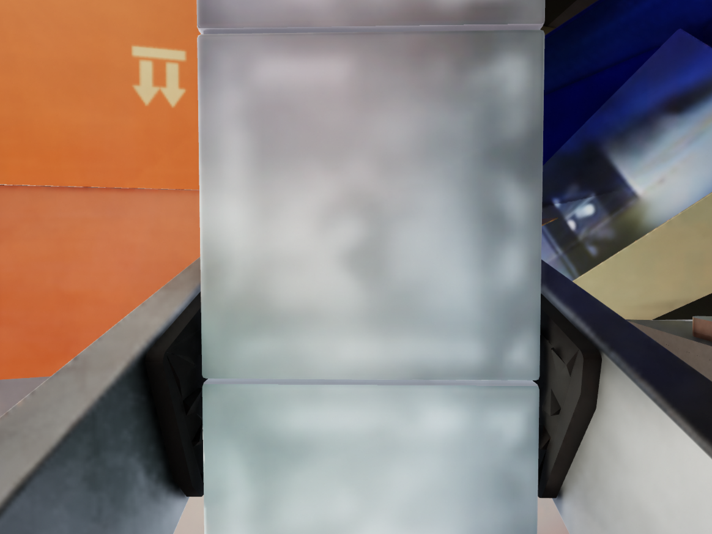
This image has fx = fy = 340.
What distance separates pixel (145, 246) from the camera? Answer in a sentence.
The distance from the camera to pixel (145, 246) comes out to 24.6 cm.
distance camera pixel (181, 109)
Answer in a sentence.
From where the picture was taken, pixel (181, 109) is about 25.6 cm away.
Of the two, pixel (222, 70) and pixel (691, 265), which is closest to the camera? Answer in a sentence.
When pixel (222, 70) and pixel (691, 265) are compared by distance to the camera, the closer is pixel (222, 70).
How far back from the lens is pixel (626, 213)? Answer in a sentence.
Along the camera's viewing axis, pixel (626, 213) is 73.7 cm out.
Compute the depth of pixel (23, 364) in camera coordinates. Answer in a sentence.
The distance between the lens and pixel (23, 364) is 21.8 cm.
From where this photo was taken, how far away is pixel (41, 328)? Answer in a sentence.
Seen from the camera, pixel (41, 328) lies at a depth of 22.3 cm.
